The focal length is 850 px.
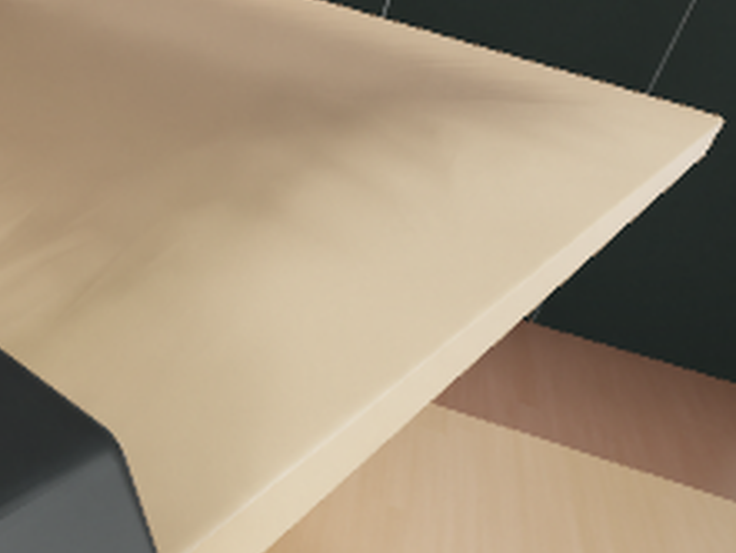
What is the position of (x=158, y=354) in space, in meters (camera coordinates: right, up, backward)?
(-0.058, -0.021, -0.237)

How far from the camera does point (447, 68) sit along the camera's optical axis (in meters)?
0.780

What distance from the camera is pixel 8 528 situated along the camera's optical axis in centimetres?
10.0

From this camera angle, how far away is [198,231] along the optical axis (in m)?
0.327

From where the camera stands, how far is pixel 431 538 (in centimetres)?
146.6

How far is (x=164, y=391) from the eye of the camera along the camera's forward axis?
0.221 meters

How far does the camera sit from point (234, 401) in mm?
228

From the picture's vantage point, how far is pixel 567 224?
46.3cm

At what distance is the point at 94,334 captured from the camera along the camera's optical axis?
0.236 metres

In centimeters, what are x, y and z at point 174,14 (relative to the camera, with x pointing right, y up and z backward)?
(-15.8, 20.7, -71.3)

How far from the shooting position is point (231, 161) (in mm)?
414
